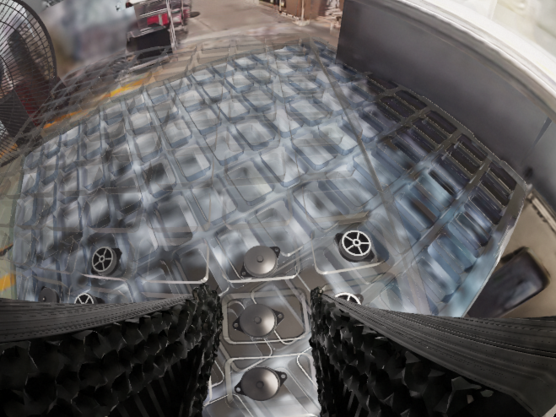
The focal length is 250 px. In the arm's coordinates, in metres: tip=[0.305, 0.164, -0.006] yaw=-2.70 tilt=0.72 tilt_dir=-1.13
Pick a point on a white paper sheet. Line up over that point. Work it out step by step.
White paper sheet: pixel (521, 53)
Where the gripper would land: (268, 322)
Gap right in the picture ≈ 0.178 m
Gap up in the picture ≈ 0.121 m
Picture right, in the arm's axes = (cos(yaw), sin(yaw)) = (cos(-2.70), sin(-2.70)) = (-0.904, -0.427)
Picture up, in the arm's axes = (-sin(yaw), cos(yaw)) = (0.427, -0.904)
Move = gap right × picture right + gap up × picture up = 0.178 × (-0.904, -0.427) + 0.121 × (0.427, -0.904) = (-0.109, -0.185) m
Goal = tip + move = (0.305, 0.164) + (-0.109, -0.185) = (0.196, -0.021) m
Distance to move = √((-0.109)² + (-0.185)²) = 0.215 m
Already lined up (within 0.02 m)? 0.215 ≥ 0.02, so no
